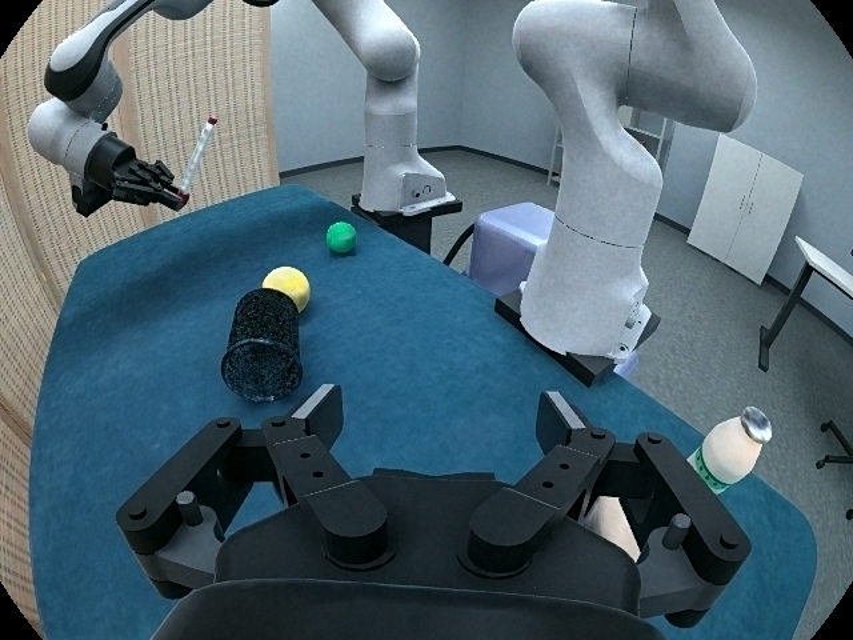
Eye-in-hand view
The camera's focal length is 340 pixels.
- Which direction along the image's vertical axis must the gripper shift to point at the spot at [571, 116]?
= up
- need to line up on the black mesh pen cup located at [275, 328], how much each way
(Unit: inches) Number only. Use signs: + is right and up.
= -6.4, +0.1
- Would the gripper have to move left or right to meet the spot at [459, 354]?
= right
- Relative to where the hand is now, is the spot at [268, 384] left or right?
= left
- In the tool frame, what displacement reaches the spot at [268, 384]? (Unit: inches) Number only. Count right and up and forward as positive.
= -7.5, -2.6, +7.0
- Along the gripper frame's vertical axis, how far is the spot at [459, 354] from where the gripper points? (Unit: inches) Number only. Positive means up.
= -1.8
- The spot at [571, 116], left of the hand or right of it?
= right
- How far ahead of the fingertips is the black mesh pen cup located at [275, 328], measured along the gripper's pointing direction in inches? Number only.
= 6.1
